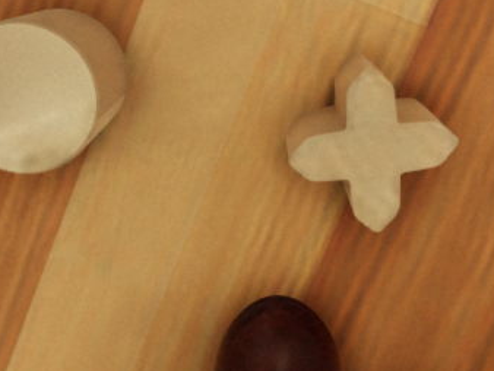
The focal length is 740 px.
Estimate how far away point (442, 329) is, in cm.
17.9
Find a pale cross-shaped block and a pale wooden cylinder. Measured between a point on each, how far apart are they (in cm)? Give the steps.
Pale cross-shaped block: at (399, 129), depth ~ 14.4 cm
Pale wooden cylinder: at (34, 83), depth ~ 13.6 cm
Difference in the image plane ~ 6.9 cm
Depth difference = 14.4 - 13.6 = 0.8 cm
Distance = sqrt(difference in the image plane**2 + depth difference**2) = sqrt(6.9**2 + 0.8**2) = 6.9 cm
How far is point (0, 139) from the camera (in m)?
0.137
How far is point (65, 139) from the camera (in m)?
0.138
